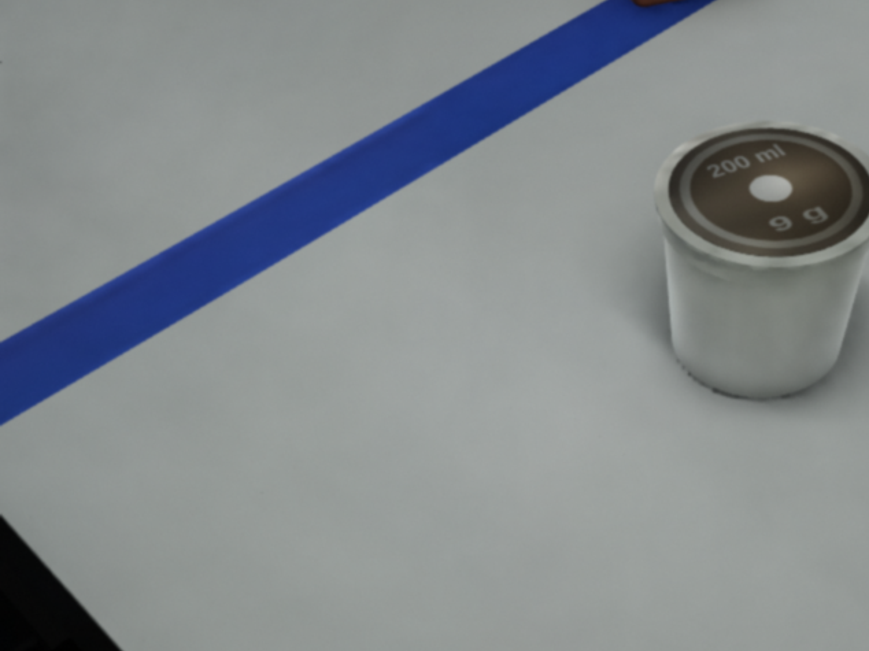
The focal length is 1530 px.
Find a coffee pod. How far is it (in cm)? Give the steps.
Location: (764, 304)
Edges: (707, 384), (795, 123)
Span in the image = sqrt((795 - 707)^2 + (384 - 123)^2) = 275 px
True span ≈ 5.8 cm
Distance from the camera = focal length * true span / span in the image = 1530 * 5.8 / 275 = 32.3 cm
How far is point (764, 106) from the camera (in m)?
0.403
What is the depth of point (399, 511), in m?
0.303
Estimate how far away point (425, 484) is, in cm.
30.9
